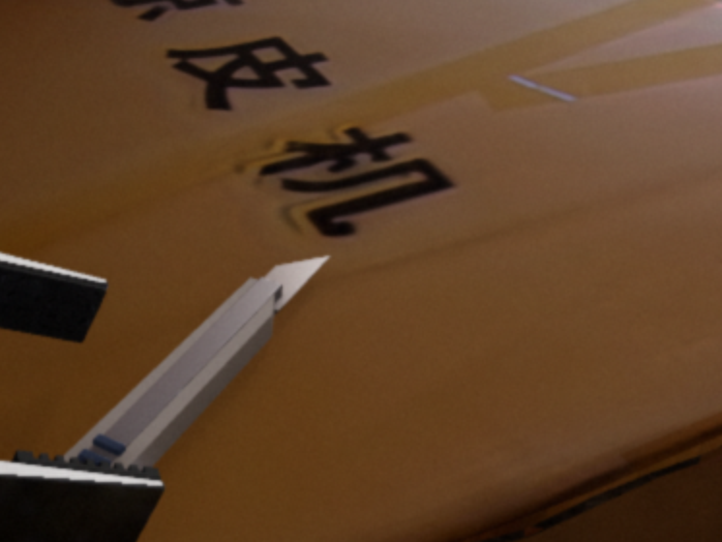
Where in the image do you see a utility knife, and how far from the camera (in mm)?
[167, 397], 333 mm

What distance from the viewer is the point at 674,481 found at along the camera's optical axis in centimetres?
34.5

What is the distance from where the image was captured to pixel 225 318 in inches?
14.38

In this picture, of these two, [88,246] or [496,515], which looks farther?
[88,246]

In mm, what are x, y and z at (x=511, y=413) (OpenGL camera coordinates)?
(49, -46, -354)

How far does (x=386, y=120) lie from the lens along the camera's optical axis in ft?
1.650

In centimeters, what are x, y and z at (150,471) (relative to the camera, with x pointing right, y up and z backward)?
(-5.5, -5.2, -28.1)

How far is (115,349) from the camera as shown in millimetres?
366

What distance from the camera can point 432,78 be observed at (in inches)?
21.24

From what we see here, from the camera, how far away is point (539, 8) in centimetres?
61.5

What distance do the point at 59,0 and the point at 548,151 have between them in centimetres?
28.0

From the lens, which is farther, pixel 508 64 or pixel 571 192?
pixel 508 64

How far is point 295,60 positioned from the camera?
547mm

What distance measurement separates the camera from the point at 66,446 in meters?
0.329

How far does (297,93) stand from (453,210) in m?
0.115

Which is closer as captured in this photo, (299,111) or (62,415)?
(62,415)

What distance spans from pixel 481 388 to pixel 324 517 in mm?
78
